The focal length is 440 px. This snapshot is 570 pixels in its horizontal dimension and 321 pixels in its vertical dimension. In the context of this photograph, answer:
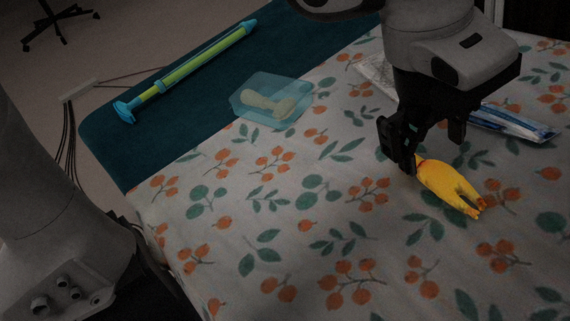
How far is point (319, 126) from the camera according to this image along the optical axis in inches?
30.59

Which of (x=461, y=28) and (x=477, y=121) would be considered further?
(x=477, y=121)

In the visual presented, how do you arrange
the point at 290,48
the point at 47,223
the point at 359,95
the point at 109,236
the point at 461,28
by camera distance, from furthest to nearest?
the point at 290,48, the point at 359,95, the point at 109,236, the point at 47,223, the point at 461,28

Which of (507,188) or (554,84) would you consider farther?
(554,84)

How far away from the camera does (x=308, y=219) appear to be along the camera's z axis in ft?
2.083

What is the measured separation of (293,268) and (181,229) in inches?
8.07

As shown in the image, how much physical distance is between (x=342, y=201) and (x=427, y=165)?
129 mm

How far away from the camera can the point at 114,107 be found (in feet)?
3.172

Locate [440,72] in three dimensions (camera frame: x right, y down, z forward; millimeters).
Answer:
(144, -82, 414)

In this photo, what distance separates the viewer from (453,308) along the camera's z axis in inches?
19.28

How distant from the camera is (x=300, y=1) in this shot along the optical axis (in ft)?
1.377

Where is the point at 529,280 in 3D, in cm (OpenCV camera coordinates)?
(26.9, 13.1, 48.9)

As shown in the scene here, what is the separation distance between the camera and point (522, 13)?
1129 mm

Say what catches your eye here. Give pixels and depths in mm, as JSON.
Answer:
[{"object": "toy water pump", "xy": [235, 34], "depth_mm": 1082}, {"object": "clear blue plastic box", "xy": [288, 120], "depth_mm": 788}, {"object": "yellow rubber chicken toy", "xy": [435, 171], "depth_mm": 584}]

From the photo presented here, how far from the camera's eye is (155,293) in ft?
2.258

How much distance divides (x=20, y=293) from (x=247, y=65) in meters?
0.630

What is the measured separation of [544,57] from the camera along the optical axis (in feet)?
2.450

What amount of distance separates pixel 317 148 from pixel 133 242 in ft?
1.072
